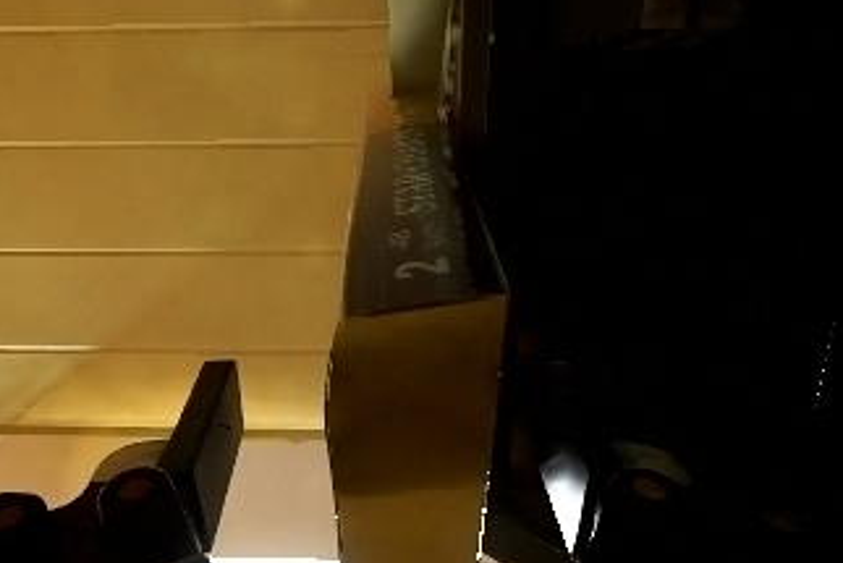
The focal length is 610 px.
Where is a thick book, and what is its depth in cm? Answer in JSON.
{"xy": [407, 553], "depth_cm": 12.8}
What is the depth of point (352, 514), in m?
0.123
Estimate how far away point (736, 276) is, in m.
0.242
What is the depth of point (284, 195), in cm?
47.2
